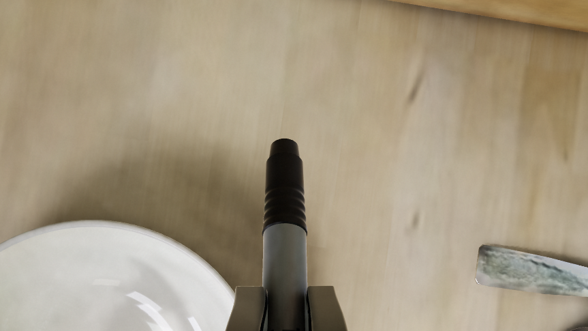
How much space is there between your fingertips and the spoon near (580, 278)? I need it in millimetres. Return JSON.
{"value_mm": 233}

